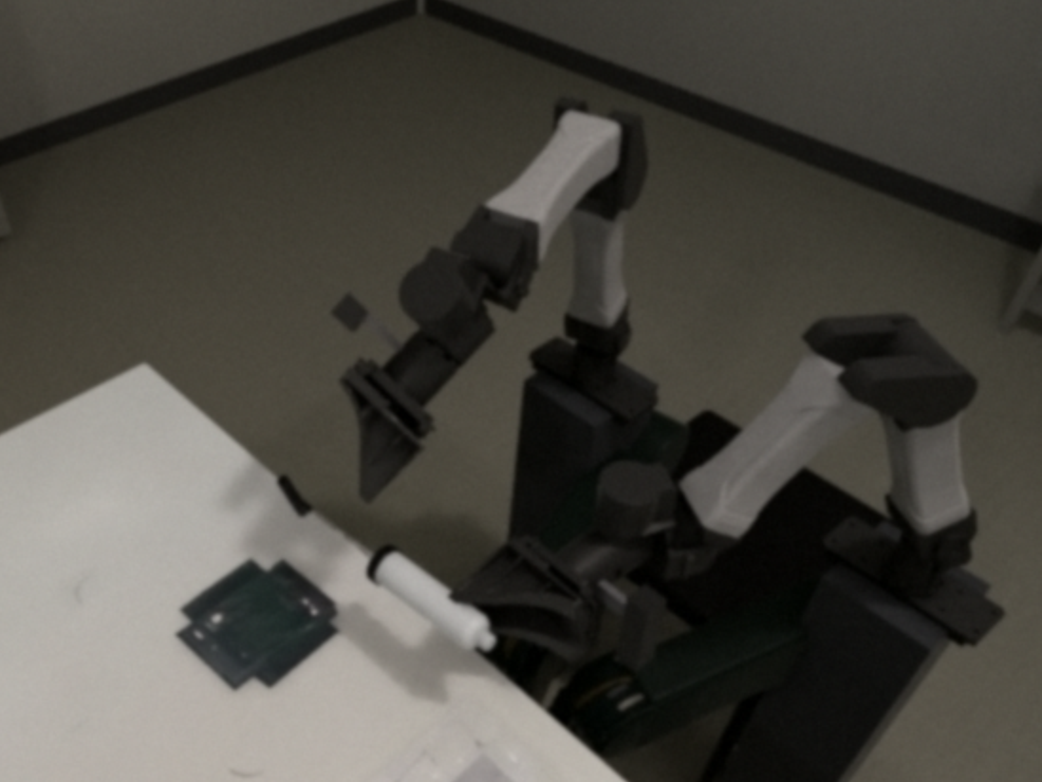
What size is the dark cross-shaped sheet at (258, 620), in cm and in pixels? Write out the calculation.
Real span: about 14.9 cm
Endpoints: (206, 664), (309, 579)
Span in pixels = sqrt((309 - 206)^2 + (664 - 579)^2) = 134 px
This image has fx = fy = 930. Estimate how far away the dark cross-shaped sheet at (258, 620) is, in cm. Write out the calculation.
Distance from the camera = focal length * real span / span in pixels = 930 * 14.9 / 134 = 103.4 cm
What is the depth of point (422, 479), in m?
2.206
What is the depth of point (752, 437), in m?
0.873
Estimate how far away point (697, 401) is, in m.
2.371
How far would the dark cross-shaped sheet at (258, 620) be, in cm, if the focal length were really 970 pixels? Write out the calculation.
Distance from the camera = focal length * real span / span in pixels = 970 * 14.9 / 134 = 107.9 cm
